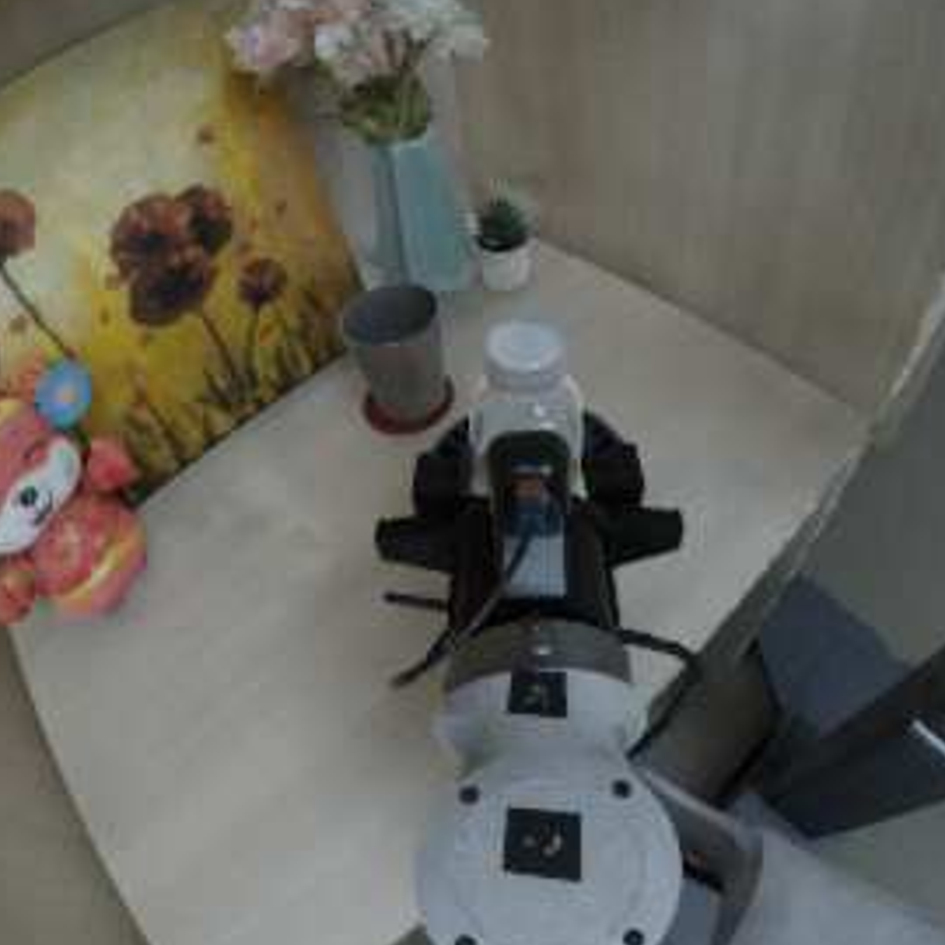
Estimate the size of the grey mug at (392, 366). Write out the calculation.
Real size: about 12.4 cm
Endpoints: (392, 283), (392, 420)
Apparent size = 420 - 283 = 137 px
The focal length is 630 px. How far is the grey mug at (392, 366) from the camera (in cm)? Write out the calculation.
Depth = focal length * real size / apparent size = 630 * 12.4 / 137 = 57.0 cm
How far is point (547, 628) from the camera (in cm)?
22.1
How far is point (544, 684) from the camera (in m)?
0.200
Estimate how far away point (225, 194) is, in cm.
47.4
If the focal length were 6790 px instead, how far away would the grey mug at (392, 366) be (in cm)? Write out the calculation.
Depth = focal length * real size / apparent size = 6790 * 12.4 / 137 = 614.6 cm
